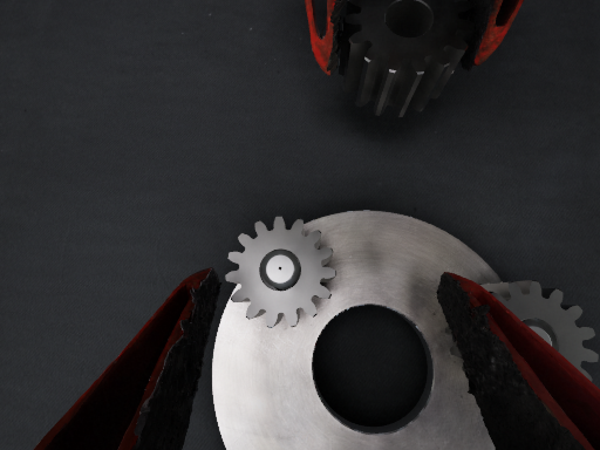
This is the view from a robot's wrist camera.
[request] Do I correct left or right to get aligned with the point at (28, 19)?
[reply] Left.
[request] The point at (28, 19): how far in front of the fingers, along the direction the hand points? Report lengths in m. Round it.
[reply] 0.15 m.
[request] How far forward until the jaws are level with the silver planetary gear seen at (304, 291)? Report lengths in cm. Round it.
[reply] 1 cm.
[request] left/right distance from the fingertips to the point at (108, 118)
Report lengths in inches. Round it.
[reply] 5 in to the left.
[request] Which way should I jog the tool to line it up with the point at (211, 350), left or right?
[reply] Left.
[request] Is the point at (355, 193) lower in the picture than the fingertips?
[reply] No.
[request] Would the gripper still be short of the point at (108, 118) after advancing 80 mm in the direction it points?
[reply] Yes.
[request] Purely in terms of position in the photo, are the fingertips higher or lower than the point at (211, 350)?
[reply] Higher.
